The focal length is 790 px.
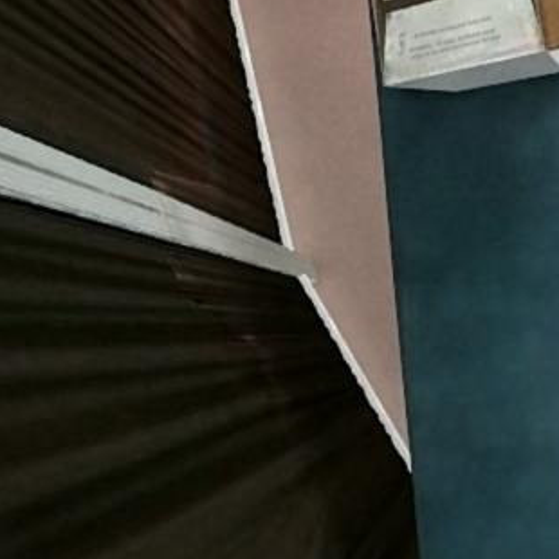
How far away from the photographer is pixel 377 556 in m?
0.83

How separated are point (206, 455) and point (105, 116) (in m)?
0.32

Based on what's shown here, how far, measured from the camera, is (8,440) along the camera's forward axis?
1.293ft

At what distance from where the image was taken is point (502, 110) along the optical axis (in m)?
0.61

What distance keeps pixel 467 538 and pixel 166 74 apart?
1.966 feet

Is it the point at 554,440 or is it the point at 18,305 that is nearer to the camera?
the point at 18,305

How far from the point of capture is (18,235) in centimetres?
51.1

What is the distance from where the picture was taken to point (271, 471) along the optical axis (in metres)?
0.69

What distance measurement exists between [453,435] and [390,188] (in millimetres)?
194

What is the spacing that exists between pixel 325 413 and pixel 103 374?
0.48 m

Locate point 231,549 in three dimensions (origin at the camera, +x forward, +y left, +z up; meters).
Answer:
(0.546, 0.031, -0.173)

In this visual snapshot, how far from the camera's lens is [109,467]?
467 millimetres

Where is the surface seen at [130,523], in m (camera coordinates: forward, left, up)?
(0.457, 0.081, -0.131)

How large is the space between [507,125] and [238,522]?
0.36 m

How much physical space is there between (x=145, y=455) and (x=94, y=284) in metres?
0.13

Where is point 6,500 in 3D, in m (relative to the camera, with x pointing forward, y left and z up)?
(0.375, 0.122, -0.097)

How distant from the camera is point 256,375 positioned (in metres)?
0.80

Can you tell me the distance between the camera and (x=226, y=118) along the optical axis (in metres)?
1.12

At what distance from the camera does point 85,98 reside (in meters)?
0.69
